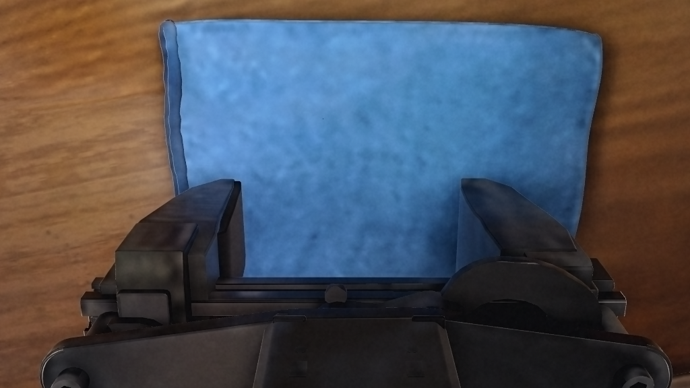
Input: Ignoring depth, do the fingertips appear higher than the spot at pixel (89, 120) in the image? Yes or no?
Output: No.
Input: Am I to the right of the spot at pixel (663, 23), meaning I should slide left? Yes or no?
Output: no
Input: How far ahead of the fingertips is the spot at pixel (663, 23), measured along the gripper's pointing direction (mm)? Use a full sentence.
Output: The approach-axis offset between the TCP and the spot at pixel (663, 23) is 12 millimeters.
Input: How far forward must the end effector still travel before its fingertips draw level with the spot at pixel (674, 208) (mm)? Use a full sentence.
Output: The forward offset of the spot at pixel (674, 208) from the gripper's fingertips along the gripper's pointing direction is 11 millimeters.
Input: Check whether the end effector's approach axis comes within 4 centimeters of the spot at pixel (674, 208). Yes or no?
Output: no
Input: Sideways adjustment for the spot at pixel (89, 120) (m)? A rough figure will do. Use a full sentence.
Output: Centering the tool tip on the spot at pixel (89, 120) calls for a sideways translation of 0.07 meters left.
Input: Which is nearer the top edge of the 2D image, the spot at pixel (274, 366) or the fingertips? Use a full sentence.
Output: The fingertips are closer to the top edge than the spot at pixel (274, 366).
